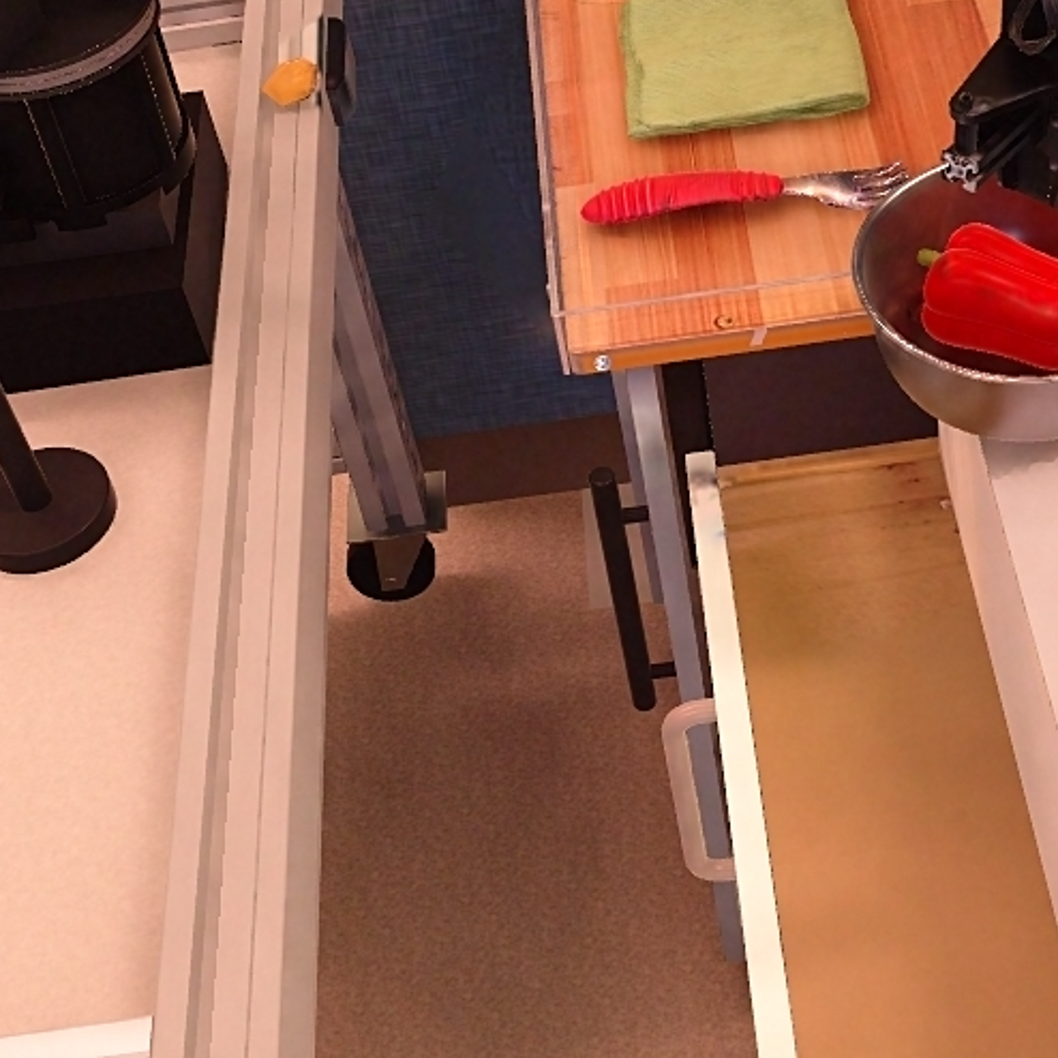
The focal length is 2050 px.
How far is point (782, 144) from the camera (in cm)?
86.8
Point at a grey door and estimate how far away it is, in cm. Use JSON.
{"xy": [664, 519], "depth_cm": 88.2}
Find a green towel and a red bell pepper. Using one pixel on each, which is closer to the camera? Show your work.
Green towel: at (748, 48), depth ≈ 90.5 cm
Red bell pepper: at (981, 290), depth ≈ 70.5 cm
Compare the depths: 70.5 < 90.5
Answer: red bell pepper
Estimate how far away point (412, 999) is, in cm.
118.6
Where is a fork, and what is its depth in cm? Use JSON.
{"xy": [630, 206], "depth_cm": 83.1}
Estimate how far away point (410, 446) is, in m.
1.315
